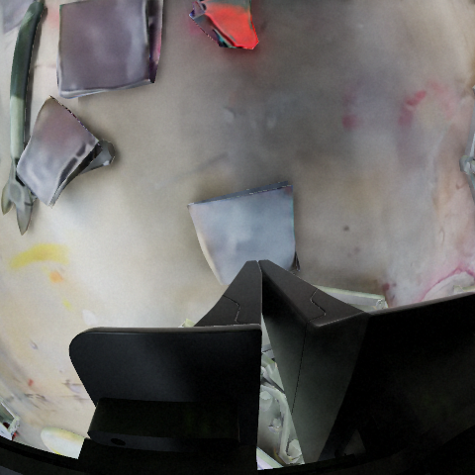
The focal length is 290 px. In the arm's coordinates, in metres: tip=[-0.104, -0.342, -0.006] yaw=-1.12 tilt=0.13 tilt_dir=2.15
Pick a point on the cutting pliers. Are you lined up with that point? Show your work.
Cutting pliers: at (10, 197)
Going straight down, the gripper lands at: (257, 238)
Error right in the picture ≈ -0.158 m
Error up in the picture ≈ 0.027 m
Picture right, in the arm's axes = (cos(yaw), sin(yaw)) = (cos(-1.12), sin(-1.12)) = (0.436, -0.900)
Picture up, in the arm's axes = (-sin(yaw), cos(yaw)) = (0.900, 0.436)
Move = error right · picture right + error up · picture up = -0.158 · (0.436, -0.900) + 0.027 · (0.900, 0.436) = (-0.045, 0.154) m
Target = tip + move = (-0.104, -0.342) + (-0.045, 0.154) = (-0.149, -0.188) m
Distance to move = √((-0.045)² + 0.154²) = 0.160 m
Lined up (within 0.02 m)? 0.160 ≥ 0.02, so no
